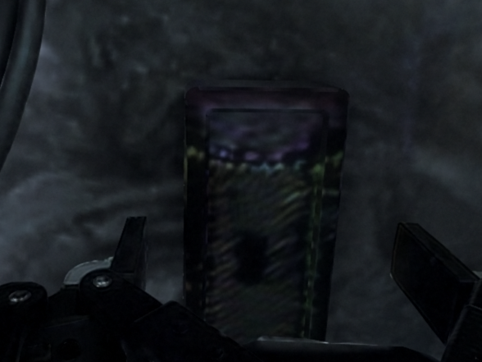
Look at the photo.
Question: how far till the fingertips are even with point (326, 341)
Give it in millimeters. Say it as you would aloud.
Answer: ten millimetres

Question: Approach-axis distance from fingertips to point (306, 78), please. Give it in millimeters. Say it as you would aloud.
Answer: twelve millimetres

Question: What lateral correction lines the TCP up with point (326, 341) (millimeters)? Say it as you would aloud.
Answer: right: thirty-one millimetres

Question: How much do the fingers need to go left or right to get in line with point (306, 78) (millimeters)? Say it as you would aloud.
Answer: right: fifteen millimetres

Question: Looking at the wrist camera feed, what's the up/down separation between point (326, 341) and the gripper's pointing line (millimeters)? Say it as you would aloud.
Answer: down: sixty millimetres

